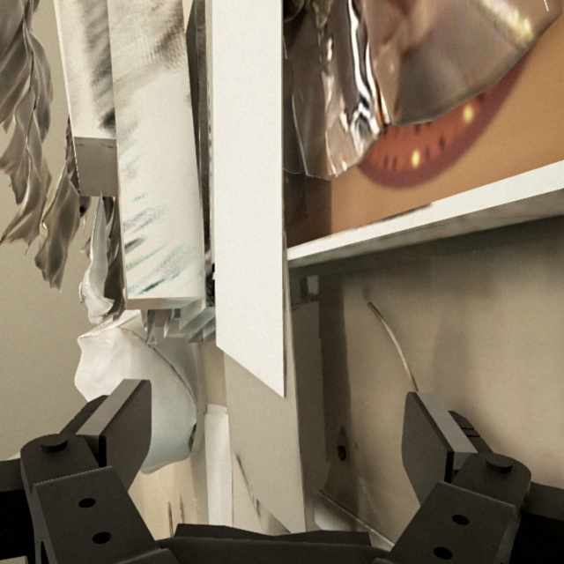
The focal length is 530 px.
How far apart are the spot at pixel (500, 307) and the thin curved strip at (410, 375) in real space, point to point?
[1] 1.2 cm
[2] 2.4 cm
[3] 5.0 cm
[3] 5.0 cm

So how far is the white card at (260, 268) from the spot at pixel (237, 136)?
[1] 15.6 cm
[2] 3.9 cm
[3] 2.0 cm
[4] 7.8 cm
[4] 7.8 cm

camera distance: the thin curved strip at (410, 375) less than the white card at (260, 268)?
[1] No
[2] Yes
[2] Yes

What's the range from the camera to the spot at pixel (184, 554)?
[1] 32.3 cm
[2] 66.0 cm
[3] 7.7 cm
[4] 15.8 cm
[3] 7.7 cm

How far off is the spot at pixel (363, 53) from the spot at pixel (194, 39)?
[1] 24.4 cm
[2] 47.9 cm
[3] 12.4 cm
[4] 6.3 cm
[1] 24.4 cm

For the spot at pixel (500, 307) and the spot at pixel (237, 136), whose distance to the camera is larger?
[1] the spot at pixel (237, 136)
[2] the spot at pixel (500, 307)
[1] the spot at pixel (237, 136)

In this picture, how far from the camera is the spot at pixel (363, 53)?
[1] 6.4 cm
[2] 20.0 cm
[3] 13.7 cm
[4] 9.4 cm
[2] 20.0 cm

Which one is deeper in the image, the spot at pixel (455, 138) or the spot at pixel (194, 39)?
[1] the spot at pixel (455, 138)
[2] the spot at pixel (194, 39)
[2] the spot at pixel (194, 39)

